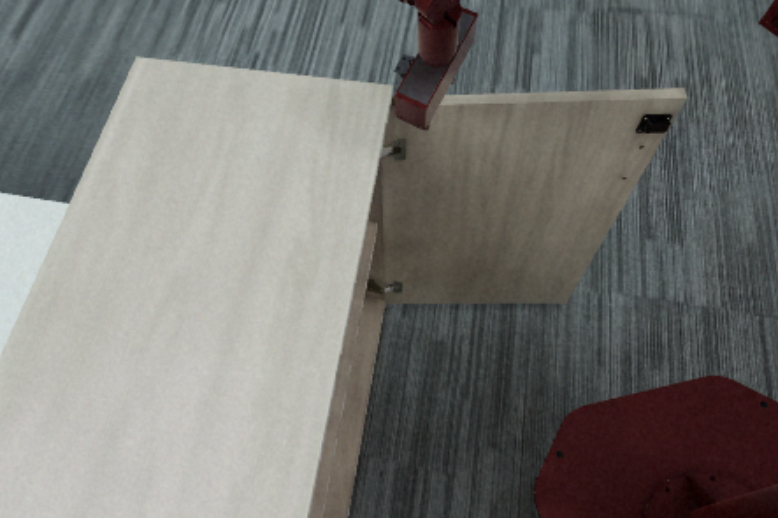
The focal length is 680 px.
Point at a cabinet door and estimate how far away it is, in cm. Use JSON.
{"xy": [492, 195], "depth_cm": 123.6}
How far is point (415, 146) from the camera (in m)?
1.109
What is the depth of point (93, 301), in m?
0.873
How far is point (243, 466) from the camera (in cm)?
75.1
